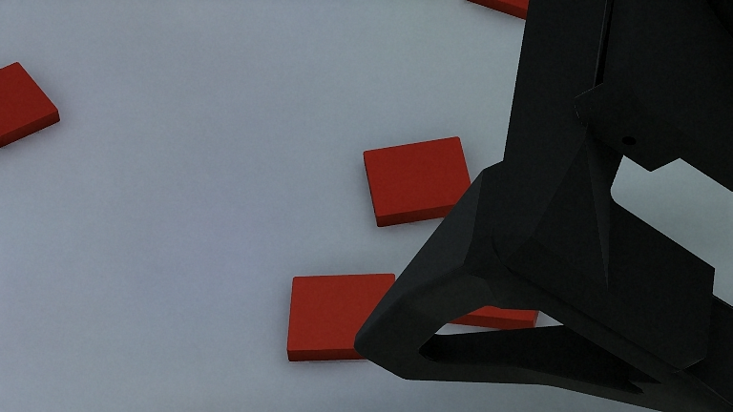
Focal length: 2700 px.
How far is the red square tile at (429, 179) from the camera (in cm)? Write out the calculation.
Physical size ≈ 2.6 cm
Edge pixels: (369, 189), (468, 173)
Apparent size = √((468 - 369)² + (189 - 173)²) = 100 px
Depth = focal length · physical size / apparent size = 2700 · 2.6 / 100 = 70.2 cm
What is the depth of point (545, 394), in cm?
64.7
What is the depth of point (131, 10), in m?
0.770
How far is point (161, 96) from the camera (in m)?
0.740
